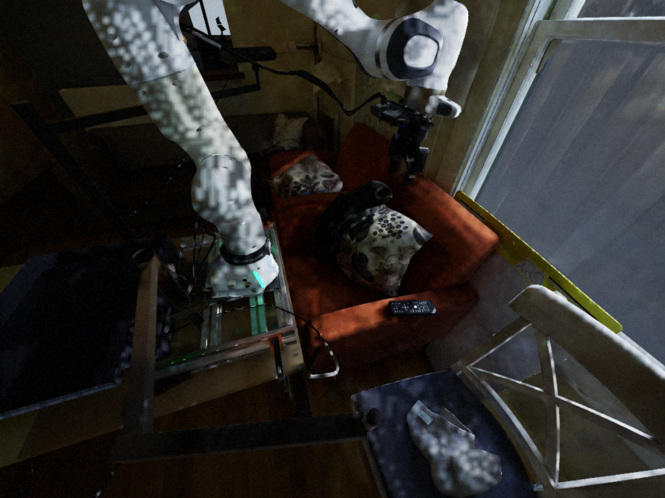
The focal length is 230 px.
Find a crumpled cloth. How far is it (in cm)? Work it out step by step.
Location: (445, 449)
Endpoints: (430, 471), (469, 429)
Size in pixels = √((469 − 430)² + (471 − 429)²) = 57 px
Actual size ≈ 15.2 cm
Depth = focal length × actual size / size in pixels = 230 × 15.2 / 57 = 61.3 cm
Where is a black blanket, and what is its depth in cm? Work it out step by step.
Location: (321, 236)
Endpoints: (333, 199), (354, 223)
Size in pixels = √((354 − 333)² + (223 − 199)²) = 32 px
Actual size ≈ 14.1 cm
Depth = focal length × actual size / size in pixels = 230 × 14.1 / 32 = 101.3 cm
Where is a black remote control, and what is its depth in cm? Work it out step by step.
Location: (426, 305)
Endpoints: (389, 308), (434, 308)
Size in pixels = 434 − 389 = 45 px
Actual size ≈ 16.2 cm
Depth = focal length × actual size / size in pixels = 230 × 16.2 / 45 = 82.8 cm
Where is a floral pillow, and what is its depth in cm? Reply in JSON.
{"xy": [392, 234], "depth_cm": 91.8}
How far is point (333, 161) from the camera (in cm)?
184.6
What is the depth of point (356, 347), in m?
0.859
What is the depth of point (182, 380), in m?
0.551
